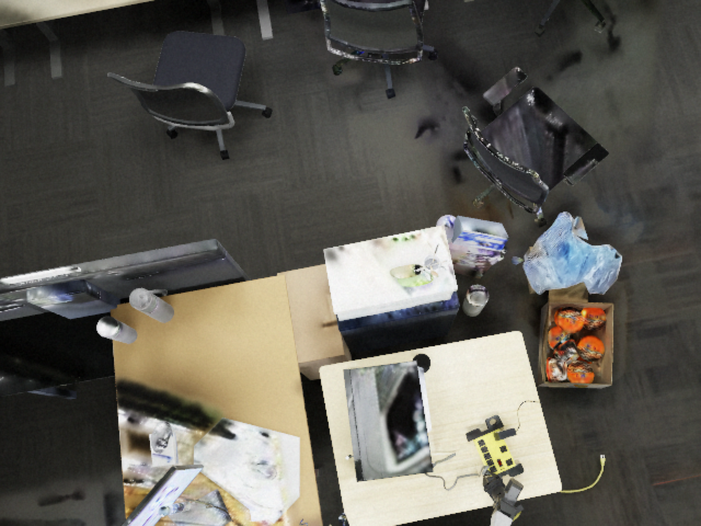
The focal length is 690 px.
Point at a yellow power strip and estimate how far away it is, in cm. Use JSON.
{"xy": [481, 441], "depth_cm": 288.1}
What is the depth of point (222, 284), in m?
3.373
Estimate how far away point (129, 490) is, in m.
3.029
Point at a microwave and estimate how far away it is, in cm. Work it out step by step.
Position in the image: (387, 434)
Endpoints: (379, 365), (392, 477)
Span in the image = √((392 - 379)² + (477 - 365)²) = 113 px
Physical span ≈ 43.1 cm
Distance from the camera = focal length × physical span / span in the image = 690 × 43.1 / 113 = 263.2 cm
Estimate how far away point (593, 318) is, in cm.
377.0
